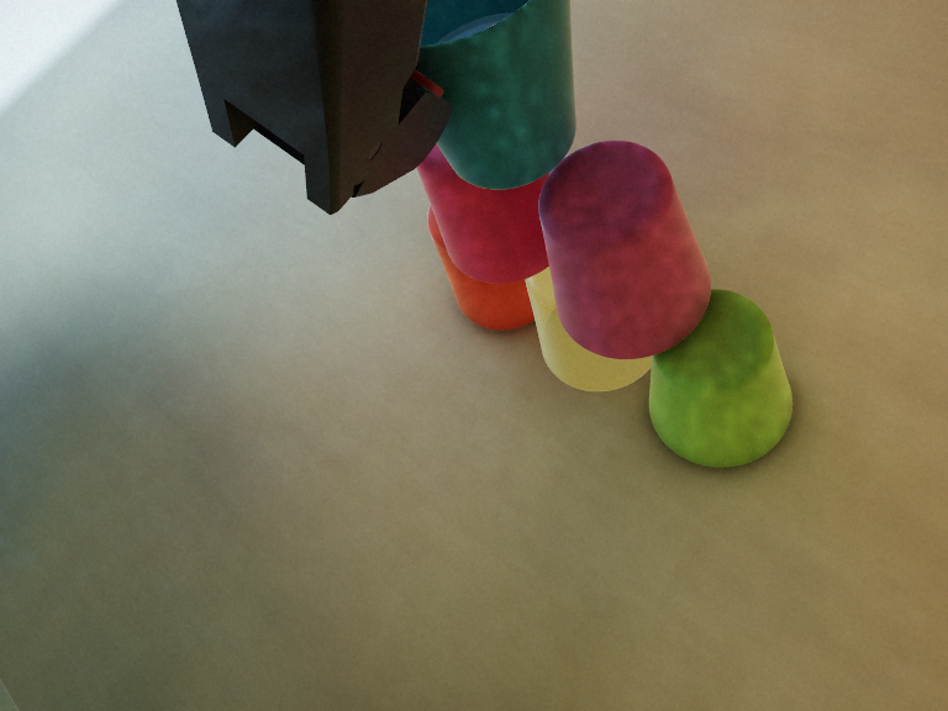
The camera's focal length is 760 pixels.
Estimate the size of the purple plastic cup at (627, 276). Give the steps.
True span ≈ 10.1 cm
Edge pixels: (584, 147), (654, 354)
Span in the image = √((654 - 584)² + (354 - 147)²) = 219 px
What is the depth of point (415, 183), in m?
0.571
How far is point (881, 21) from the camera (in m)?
0.500
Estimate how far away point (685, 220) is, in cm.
32.4
